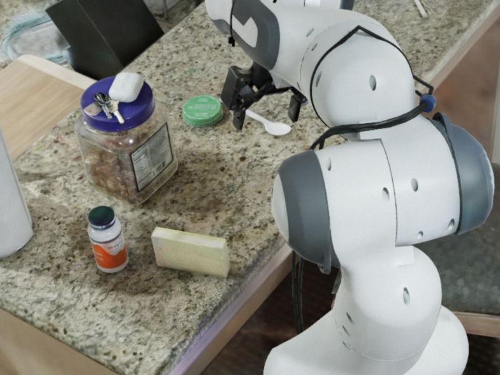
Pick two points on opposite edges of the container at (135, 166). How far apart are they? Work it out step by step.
Real size ≈ 15.0 cm
Edges: (83, 164), (174, 146)
Size in pixels = √((174 - 83)² + (164 - 146)²) = 93 px
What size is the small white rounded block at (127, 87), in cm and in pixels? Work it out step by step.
Real size ≈ 4.6 cm
Edges: (113, 81), (138, 93)
Size in pixels = √((138 - 113)² + (93 - 81)²) = 28 px
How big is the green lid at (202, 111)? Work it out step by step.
Real size ≈ 7.2 cm
Edges: (182, 111), (223, 111)
Size in pixels = 223 - 182 = 41 px
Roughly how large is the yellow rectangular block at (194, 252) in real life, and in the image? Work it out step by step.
Real size ≈ 11.8 cm
Edges: (153, 245), (228, 258)
Size in pixels = √((228 - 153)² + (258 - 245)²) = 76 px
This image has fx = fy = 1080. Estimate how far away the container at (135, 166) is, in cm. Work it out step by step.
Distance = focal length · real size / size in pixels = 1080 · 15.0 / 93 = 174.2 cm
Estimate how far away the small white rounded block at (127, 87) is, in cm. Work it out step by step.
Distance = focal length · real size / size in pixels = 1080 · 4.6 / 28 = 177.4 cm
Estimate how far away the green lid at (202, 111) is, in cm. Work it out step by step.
Distance = focal length · real size / size in pixels = 1080 · 7.2 / 41 = 189.7 cm
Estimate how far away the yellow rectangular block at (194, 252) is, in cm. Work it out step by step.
Distance = focal length · real size / size in pixels = 1080 · 11.8 / 76 = 167.7 cm
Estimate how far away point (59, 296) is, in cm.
165.0
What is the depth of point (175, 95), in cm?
197.1
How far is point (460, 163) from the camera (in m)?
1.028
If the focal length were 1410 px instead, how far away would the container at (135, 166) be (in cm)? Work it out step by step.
Distance = focal length · real size / size in pixels = 1410 · 15.0 / 93 = 227.4 cm
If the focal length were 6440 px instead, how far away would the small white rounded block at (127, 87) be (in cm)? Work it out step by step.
Distance = focal length · real size / size in pixels = 6440 · 4.6 / 28 = 1058.0 cm
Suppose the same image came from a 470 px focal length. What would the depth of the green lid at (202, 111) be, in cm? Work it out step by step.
Distance = focal length · real size / size in pixels = 470 · 7.2 / 41 = 82.5 cm
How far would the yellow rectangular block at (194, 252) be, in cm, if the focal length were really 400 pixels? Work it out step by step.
Distance = focal length · real size / size in pixels = 400 · 11.8 / 76 = 62.1 cm
